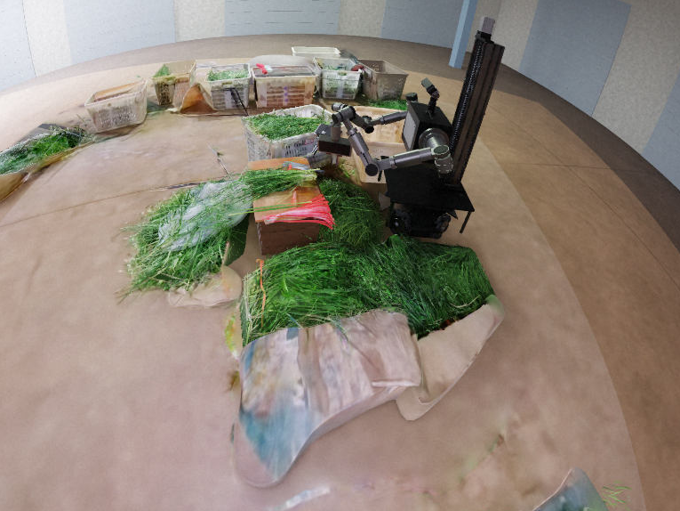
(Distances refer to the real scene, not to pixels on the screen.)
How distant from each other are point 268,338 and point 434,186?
126.8 cm

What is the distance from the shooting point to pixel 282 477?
39.78 inches

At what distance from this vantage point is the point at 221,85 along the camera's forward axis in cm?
296.4

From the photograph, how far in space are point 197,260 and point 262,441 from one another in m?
0.989

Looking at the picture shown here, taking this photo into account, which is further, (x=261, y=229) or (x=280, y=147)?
(x=280, y=147)

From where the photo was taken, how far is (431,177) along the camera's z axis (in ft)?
6.389

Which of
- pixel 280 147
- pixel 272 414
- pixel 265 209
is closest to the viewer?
pixel 272 414

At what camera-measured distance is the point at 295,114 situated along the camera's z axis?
8.112 feet

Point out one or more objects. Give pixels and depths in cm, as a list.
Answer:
- flat beige slab (456,345): 130.9 cm
- draped cloth (328,388): 116.1 cm

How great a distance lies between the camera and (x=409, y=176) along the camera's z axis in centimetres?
193.7

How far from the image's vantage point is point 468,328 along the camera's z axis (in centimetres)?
137.5

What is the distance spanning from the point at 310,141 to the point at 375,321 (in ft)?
4.635

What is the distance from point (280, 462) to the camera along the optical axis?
103.2 centimetres

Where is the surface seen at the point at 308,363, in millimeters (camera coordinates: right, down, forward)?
(-121, 409, 1223)

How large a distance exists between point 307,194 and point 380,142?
2.406ft

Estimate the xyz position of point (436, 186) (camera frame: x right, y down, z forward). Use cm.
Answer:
(56.5, -40.2, 187.4)

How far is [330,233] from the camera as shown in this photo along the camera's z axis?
6.203ft

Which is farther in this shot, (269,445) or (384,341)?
(384,341)
